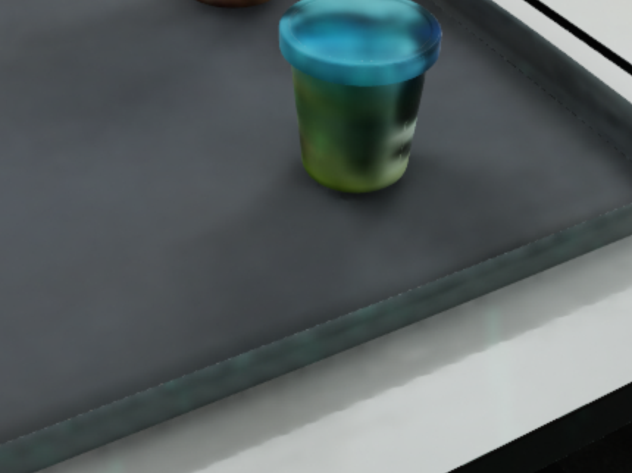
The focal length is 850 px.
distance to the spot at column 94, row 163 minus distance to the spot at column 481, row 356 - 84 mm
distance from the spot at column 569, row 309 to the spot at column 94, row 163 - 229 mm
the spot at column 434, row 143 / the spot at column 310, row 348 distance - 157 mm
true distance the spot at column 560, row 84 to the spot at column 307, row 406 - 245 mm
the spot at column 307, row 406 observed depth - 317 mm
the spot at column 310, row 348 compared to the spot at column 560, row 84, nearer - the spot at column 310, row 348
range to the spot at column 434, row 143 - 431 mm
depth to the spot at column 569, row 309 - 350 mm
